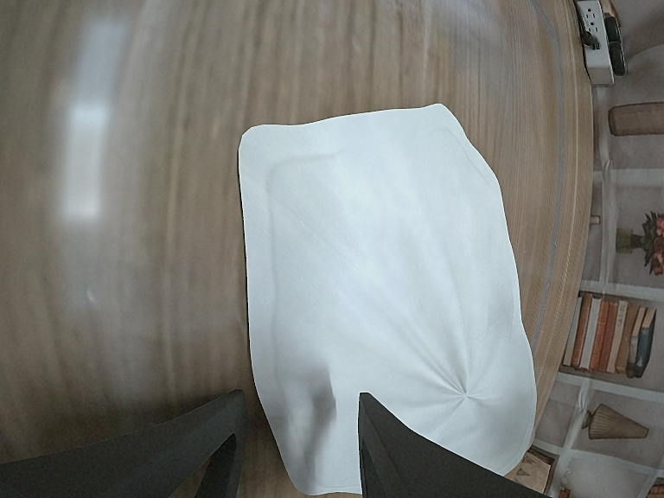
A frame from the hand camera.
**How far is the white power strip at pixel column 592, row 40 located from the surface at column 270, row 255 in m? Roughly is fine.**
0.60

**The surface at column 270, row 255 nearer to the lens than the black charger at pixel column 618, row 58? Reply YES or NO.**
YES

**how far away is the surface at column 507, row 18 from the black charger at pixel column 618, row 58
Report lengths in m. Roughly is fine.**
0.39

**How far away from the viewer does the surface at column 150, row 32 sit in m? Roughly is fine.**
0.06

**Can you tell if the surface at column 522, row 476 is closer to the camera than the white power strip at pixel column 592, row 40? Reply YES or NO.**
NO

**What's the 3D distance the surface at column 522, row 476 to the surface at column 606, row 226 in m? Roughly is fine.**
0.53

